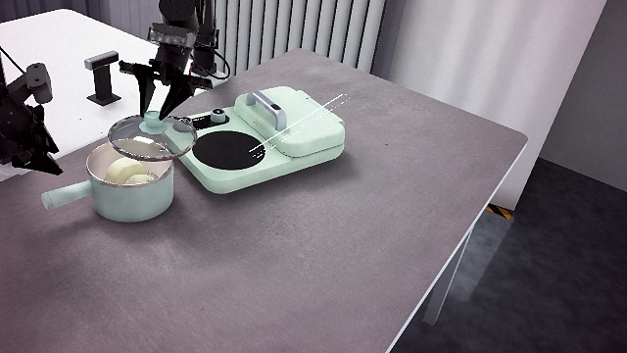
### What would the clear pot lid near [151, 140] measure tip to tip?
About 0.157 meters

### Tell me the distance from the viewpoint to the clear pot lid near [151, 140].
About 0.947 meters

